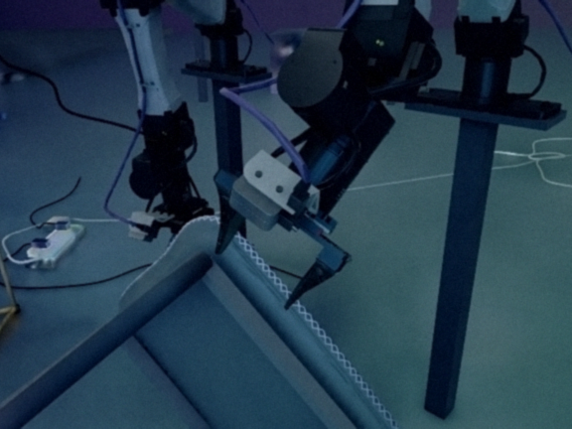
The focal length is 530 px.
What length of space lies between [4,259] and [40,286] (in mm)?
230

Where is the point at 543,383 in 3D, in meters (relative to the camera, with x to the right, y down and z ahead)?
(0.531, 0.350, 1.122)

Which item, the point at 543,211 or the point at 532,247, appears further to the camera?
the point at 543,211

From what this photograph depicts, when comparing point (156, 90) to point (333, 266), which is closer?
point (333, 266)

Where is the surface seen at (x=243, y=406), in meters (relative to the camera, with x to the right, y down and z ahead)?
(-0.061, 0.276, 0.755)

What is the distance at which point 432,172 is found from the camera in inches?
88.84

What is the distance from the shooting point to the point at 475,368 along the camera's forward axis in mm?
1163

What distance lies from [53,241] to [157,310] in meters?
1.27

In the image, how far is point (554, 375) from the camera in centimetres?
114.4

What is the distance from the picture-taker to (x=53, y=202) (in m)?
2.03

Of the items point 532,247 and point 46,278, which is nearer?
point 46,278

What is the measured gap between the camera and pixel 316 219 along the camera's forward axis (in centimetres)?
45.0

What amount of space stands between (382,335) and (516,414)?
1.069 ft

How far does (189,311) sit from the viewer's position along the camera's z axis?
725mm

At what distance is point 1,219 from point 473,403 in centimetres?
167.1

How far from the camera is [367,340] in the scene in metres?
1.25

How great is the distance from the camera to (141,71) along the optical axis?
849 millimetres

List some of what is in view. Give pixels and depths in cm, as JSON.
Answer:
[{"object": "white power strip", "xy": [63, 226], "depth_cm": 171.3}]
